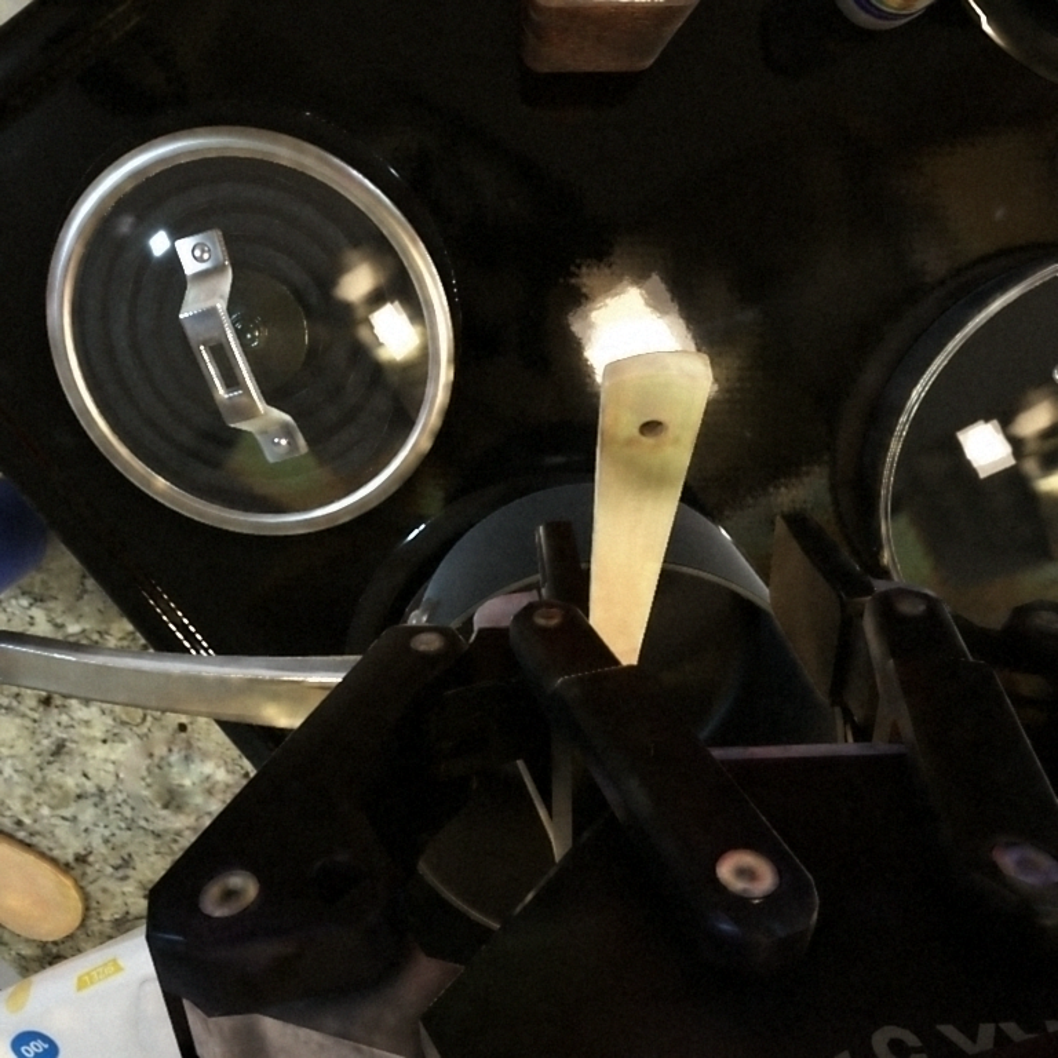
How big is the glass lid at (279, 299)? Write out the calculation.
Actual span ≈ 17.6 cm
Edge pixels: (115, 465), (385, 194)
Span in pixels = √((385 − 115)² + (465 − 194)²) = 383 px
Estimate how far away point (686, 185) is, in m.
0.363
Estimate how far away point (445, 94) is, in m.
0.350
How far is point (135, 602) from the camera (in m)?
0.416
